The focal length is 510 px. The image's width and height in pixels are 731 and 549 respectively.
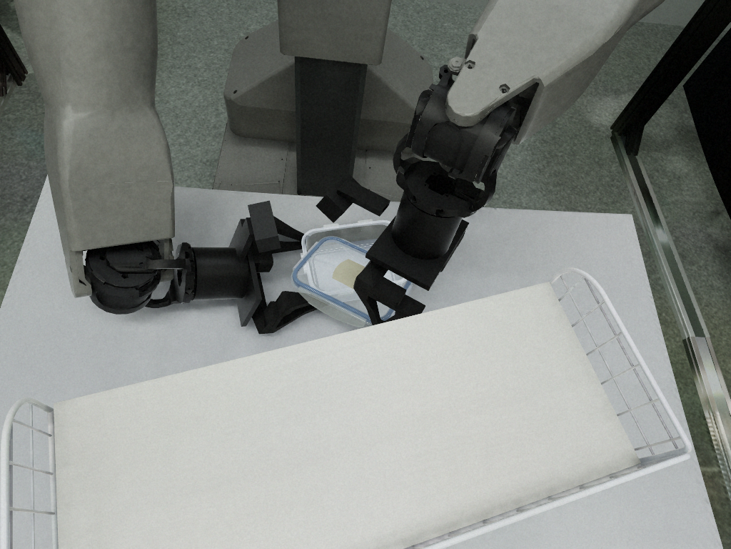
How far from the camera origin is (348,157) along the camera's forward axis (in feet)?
3.42

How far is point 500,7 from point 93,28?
0.994 feet

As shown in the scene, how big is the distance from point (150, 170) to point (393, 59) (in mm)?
842

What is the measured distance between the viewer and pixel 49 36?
0.38 m

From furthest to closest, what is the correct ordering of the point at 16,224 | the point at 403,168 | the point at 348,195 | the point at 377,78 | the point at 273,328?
the point at 16,224 → the point at 377,78 → the point at 273,328 → the point at 348,195 → the point at 403,168

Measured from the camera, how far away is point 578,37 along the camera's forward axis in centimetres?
35.2

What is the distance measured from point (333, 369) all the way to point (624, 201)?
1.51m

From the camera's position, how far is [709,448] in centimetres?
124.4

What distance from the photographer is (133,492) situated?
1.049 ft

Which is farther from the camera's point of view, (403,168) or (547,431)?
(403,168)

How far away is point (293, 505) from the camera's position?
1.069 ft

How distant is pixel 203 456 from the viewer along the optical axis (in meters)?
0.33

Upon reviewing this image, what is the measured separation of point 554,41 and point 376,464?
31.7 cm

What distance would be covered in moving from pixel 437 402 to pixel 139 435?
0.673 feet

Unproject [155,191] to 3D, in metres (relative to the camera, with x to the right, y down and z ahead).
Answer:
(-0.189, -0.075, 0.455)

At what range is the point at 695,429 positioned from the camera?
1264 millimetres

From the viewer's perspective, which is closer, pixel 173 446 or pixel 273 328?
pixel 173 446

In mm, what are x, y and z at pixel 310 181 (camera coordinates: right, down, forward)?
(-120, -205, 1114)

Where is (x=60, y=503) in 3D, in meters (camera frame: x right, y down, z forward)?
(-0.189, 0.141, 0.312)

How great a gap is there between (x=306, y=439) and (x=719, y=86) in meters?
1.71

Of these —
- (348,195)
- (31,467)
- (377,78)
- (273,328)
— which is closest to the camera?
(31,467)

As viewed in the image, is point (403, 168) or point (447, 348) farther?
point (403, 168)

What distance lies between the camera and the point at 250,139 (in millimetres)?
1214
